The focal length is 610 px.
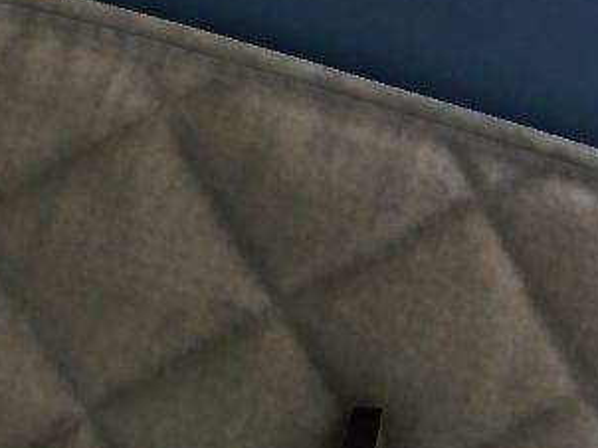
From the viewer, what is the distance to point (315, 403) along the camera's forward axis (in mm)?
148

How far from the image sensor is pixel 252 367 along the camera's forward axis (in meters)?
0.15

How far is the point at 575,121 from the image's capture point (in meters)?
0.14

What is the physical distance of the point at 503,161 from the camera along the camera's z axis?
0.449ft

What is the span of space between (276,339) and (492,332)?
0.05 meters

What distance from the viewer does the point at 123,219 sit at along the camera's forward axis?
149mm

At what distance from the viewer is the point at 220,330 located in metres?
0.15

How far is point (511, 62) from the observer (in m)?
0.14

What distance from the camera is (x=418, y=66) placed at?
0.15 m

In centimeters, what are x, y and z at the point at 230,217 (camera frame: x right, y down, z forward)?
(-1.4, -0.2, 14.6)

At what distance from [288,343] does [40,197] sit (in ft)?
0.21

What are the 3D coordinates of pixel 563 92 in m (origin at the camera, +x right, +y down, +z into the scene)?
(0.065, -0.033, 0.141)

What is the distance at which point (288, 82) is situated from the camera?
142mm

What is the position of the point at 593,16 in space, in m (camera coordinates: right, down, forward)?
(0.072, -0.051, 0.138)
